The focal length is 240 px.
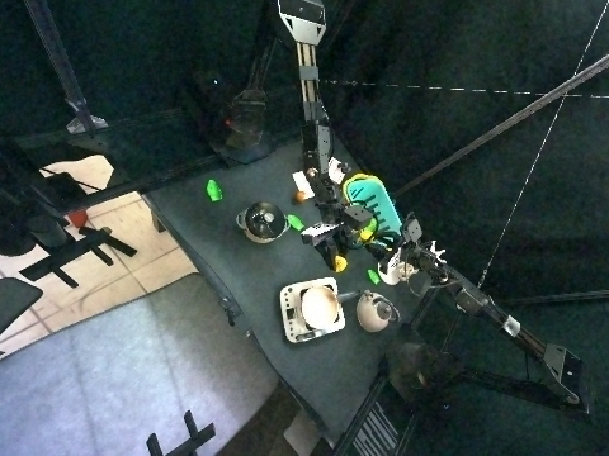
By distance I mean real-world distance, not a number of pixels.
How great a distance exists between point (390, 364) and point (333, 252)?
0.470m

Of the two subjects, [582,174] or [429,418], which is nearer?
[582,174]

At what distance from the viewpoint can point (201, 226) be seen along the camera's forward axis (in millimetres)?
699

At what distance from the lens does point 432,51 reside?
2.208 ft

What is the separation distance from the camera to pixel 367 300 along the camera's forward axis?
2.539ft

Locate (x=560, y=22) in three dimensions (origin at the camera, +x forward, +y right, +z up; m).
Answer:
(0.470, 0.576, 0.462)

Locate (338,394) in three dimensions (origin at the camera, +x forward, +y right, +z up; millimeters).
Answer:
(684, 104, -473)

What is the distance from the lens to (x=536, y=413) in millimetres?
584

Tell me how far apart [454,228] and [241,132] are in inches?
32.49

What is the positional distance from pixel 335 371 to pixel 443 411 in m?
0.372

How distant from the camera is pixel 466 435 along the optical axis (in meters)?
0.655

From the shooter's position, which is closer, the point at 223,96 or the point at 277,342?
the point at 277,342

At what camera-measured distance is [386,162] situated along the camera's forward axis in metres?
0.962

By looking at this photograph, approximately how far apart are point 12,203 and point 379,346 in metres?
0.879

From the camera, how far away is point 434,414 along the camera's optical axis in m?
0.735

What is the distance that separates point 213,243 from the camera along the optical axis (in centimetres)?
69.6

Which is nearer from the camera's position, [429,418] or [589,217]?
[589,217]

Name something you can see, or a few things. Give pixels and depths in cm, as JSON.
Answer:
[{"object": "cream kettle", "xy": [367, 319], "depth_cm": 75.2}, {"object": "toy cookware", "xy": [265, 227], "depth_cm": 69.3}, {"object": "cream frying pan", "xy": [322, 312], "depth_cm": 71.0}]
